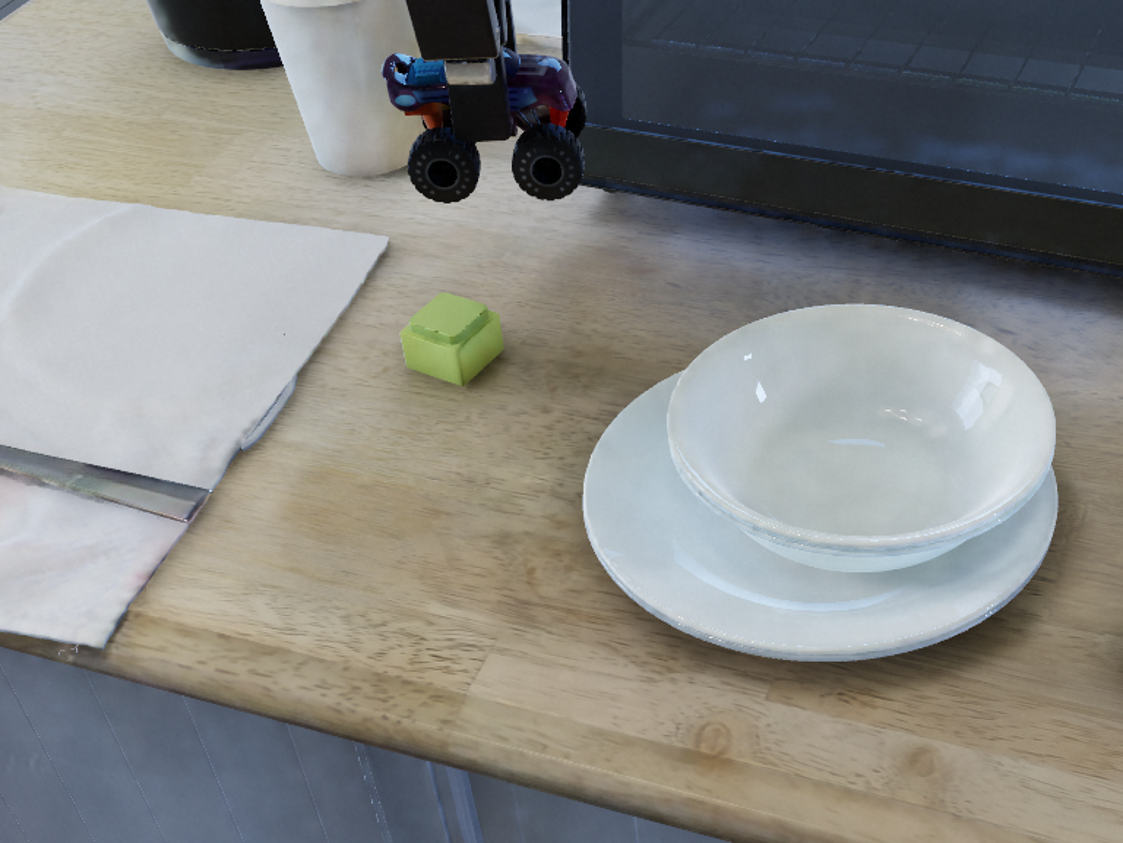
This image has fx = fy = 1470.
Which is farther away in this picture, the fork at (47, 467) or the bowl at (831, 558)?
the fork

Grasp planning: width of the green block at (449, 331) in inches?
1.7 inches

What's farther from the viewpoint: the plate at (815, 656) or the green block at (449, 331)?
the green block

